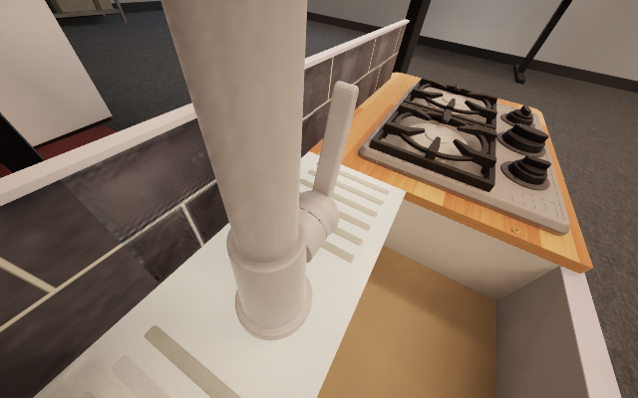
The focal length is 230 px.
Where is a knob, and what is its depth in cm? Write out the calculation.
Position in the image: (516, 139)
Opposite edges: (519, 150), (529, 126)
Apparent size = sqrt((529 - 519)^2 + (150 - 126)^2) = 26 px
Actual size: about 3.3 cm
Distance = focal length * actual size / apparent size = 230 * 3.3 / 26 = 29.2 cm
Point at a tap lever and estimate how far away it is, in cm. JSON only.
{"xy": [346, 93], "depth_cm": 10.8}
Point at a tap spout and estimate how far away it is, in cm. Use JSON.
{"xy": [257, 84], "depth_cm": 4.4}
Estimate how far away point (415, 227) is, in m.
0.264
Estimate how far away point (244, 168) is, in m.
0.057
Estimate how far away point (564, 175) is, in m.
1.236
